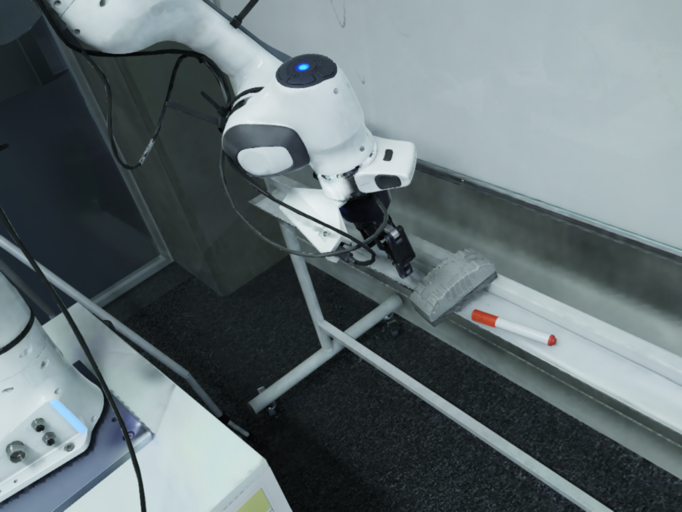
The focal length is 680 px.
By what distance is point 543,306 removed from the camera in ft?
3.374

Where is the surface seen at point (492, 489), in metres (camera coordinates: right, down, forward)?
(0.351, 0.541, 1.569)

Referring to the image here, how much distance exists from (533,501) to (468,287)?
0.713 meters

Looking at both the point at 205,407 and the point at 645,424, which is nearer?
the point at 645,424

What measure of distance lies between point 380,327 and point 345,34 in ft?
3.905

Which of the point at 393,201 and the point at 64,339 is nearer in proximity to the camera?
the point at 64,339

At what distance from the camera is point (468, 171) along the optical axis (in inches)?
38.17

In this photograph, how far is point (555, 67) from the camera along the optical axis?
0.761 metres

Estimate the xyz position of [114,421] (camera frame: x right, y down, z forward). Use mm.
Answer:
(-335, 243, 1001)

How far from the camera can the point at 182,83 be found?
6.512 feet

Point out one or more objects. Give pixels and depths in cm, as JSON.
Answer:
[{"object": "white marker", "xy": [525, 331], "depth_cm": 101.1}, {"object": "grey whiteboard eraser", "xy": [442, 288], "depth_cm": 105.8}]

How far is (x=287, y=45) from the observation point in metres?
1.167

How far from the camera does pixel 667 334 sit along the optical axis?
4.208 ft

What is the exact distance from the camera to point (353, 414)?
1835 millimetres

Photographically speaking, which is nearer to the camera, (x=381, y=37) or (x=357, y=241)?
(x=357, y=241)

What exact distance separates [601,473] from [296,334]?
0.978 metres

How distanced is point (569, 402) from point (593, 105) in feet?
3.525

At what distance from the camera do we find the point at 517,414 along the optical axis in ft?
5.623
